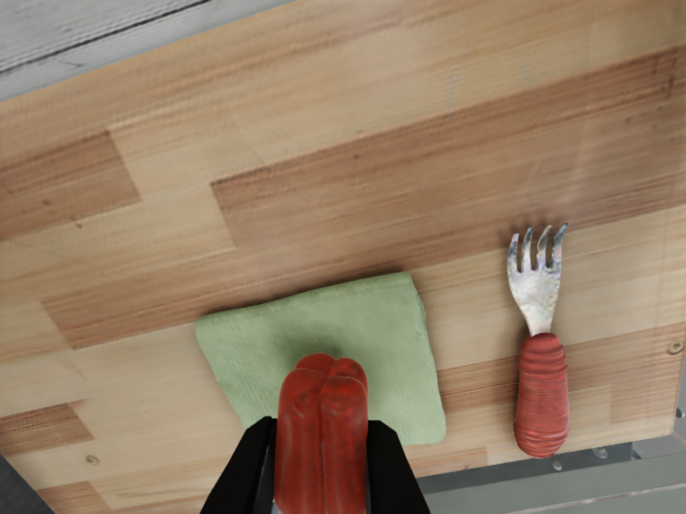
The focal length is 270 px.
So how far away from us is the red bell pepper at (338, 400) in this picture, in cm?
9.1 centimeters.
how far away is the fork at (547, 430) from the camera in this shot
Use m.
0.131 meters.
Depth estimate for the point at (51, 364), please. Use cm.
14.3 centimeters.
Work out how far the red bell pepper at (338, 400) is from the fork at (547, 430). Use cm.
11.5 centimeters.
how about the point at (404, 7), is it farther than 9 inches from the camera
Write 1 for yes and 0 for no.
0
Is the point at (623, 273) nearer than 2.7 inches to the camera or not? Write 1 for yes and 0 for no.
0
